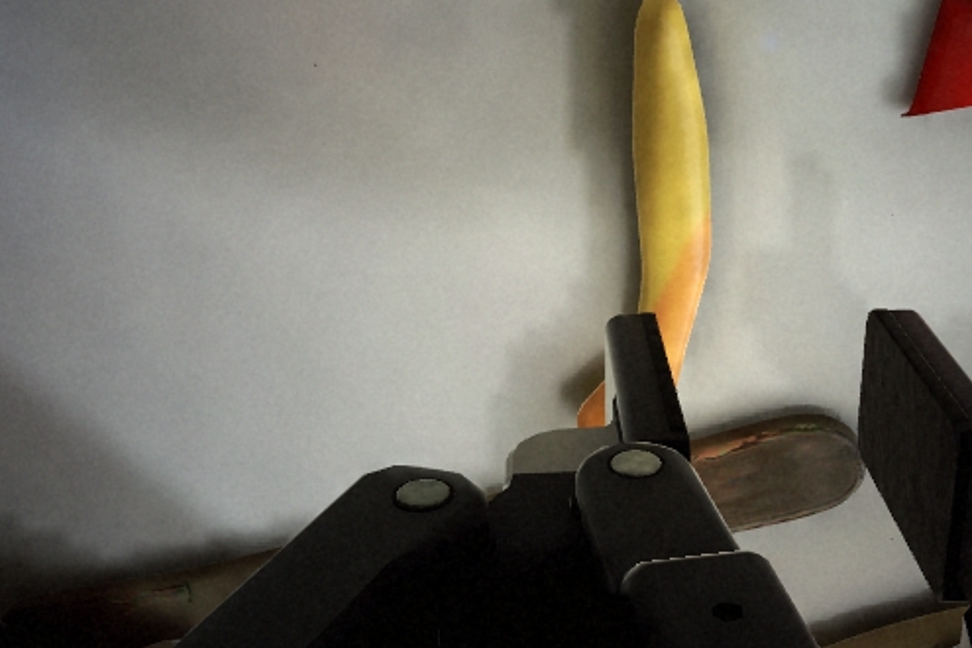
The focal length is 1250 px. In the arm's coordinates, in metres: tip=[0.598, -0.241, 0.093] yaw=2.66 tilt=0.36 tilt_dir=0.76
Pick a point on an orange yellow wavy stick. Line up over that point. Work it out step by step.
Orange yellow wavy stick: at (682, 232)
Where the gripper would land: (742, 121)
Error right in the image ≈ -0.009 m
Error up in the image ≈ -0.017 m
Image right, in the arm's axes = (cos(yaw), sin(yaw)) = (cos(2.66), sin(2.66)) = (-0.886, 0.463)
Image up, in the arm's axes = (-sin(yaw), cos(yaw)) = (-0.463, -0.886)
Move = error right × image right + error up × image up = -0.009 × (-0.886, 0.463) + (-0.017) × (-0.463, -0.886) = (0.016, 0.011) m
New position = tip + move = (0.598, -0.241) + (0.016, 0.011) = (0.614, -0.230) m
Length of the move = √(0.016² + 0.011²) = 0.019 m
Already lined up (within 0.02 m)? 0.019 < 0.02, so yes
